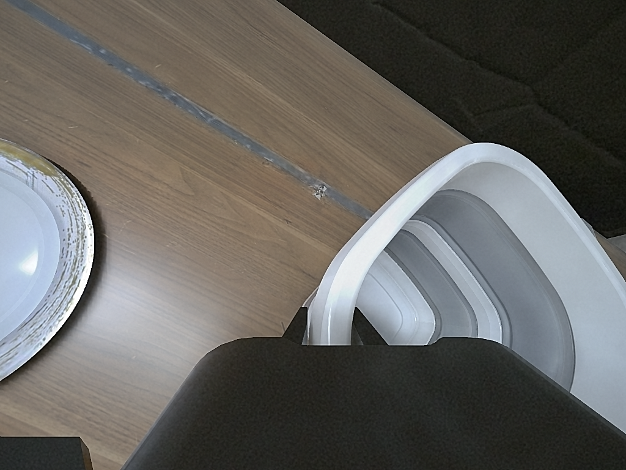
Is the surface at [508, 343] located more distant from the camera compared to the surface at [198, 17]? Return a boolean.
False
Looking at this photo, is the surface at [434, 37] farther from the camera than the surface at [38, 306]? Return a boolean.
True
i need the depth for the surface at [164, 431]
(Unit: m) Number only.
0.021
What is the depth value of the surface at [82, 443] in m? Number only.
0.063
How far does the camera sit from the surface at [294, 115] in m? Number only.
0.400
